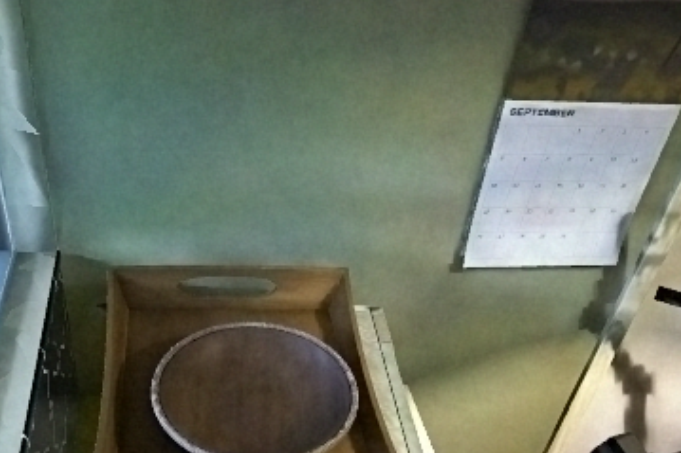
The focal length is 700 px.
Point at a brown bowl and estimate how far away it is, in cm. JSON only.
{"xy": [241, 423], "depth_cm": 87.1}
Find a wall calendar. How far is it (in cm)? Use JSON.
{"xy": [560, 146], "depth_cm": 111.5}
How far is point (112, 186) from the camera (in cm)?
104.7
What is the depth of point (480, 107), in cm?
106.2
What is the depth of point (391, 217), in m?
1.17
